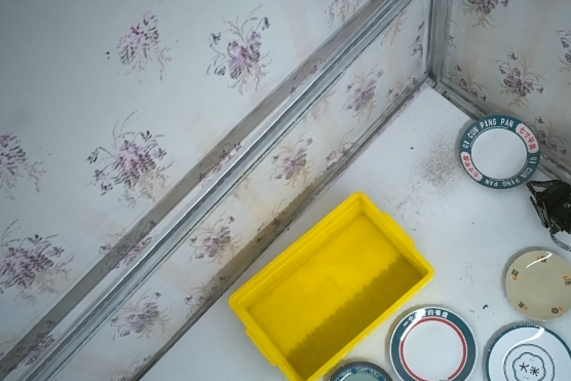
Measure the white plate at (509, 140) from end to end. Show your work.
Actual size ≈ 18.3 cm
Edge pixels: (459, 151), (540, 151)
Apparent size = 540 - 459 = 81 px
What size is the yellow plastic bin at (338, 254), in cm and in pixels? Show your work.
Actual size ≈ 37.8 cm
Edge pixels: (259, 350), (400, 227)
Apparent size = sqrt((400 - 259)^2 + (350 - 227)^2) = 187 px
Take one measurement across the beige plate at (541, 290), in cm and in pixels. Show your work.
Actual size ≈ 15.1 cm
Edge pixels: (541, 250), (541, 320)
Apparent size = 320 - 250 = 70 px
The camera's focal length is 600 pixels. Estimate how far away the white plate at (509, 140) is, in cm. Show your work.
Distance from the camera = focal length * actual size / apparent size = 600 * 18.3 / 81 = 135.6 cm
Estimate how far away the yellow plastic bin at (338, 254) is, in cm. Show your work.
Distance from the camera = focal length * actual size / apparent size = 600 * 37.8 / 187 = 121.3 cm
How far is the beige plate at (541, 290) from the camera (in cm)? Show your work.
Distance from the camera = focal length * actual size / apparent size = 600 * 15.1 / 70 = 129.4 cm
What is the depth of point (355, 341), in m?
1.18
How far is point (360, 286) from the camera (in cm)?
131.1
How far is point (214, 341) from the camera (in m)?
1.30
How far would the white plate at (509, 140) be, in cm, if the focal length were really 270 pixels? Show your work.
Distance from the camera = focal length * actual size / apparent size = 270 * 18.3 / 81 = 61.0 cm
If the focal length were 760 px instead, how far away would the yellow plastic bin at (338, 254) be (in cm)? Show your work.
Distance from the camera = focal length * actual size / apparent size = 760 * 37.8 / 187 = 153.6 cm
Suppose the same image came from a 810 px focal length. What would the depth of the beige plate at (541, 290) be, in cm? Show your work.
Distance from the camera = focal length * actual size / apparent size = 810 * 15.1 / 70 = 174.7 cm
